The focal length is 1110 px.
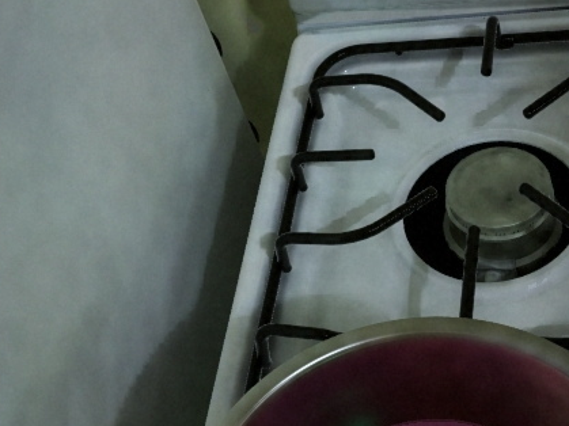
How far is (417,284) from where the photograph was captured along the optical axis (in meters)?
0.623

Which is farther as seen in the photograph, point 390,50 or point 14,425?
point 390,50

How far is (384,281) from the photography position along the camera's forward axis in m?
0.630

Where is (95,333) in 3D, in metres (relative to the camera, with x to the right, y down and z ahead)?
(-0.098, 0.062, 0.572)

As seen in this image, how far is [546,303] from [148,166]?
0.237 metres

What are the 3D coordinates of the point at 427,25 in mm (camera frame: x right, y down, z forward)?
(91, -120, 710)

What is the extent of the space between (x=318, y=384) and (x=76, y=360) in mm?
149

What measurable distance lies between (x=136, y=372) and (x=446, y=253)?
0.691ft

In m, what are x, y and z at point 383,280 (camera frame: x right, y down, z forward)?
(0.056, 0.038, 0.631)

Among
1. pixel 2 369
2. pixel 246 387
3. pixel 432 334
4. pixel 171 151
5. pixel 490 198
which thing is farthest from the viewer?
pixel 171 151

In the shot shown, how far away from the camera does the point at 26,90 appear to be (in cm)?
51.5

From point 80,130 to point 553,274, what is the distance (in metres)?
0.263

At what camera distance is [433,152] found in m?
0.673

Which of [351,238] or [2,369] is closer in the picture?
[2,369]

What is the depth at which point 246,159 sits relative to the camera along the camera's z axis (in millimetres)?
810

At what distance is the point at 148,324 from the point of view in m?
0.635

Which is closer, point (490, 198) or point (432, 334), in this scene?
point (432, 334)

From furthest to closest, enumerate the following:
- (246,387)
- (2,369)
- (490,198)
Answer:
(490,198)
(246,387)
(2,369)

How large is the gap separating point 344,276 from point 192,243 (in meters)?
0.114

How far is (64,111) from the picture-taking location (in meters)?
0.549

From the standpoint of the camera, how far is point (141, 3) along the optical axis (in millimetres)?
644

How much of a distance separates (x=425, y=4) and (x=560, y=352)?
33.6cm

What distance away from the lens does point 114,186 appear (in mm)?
600
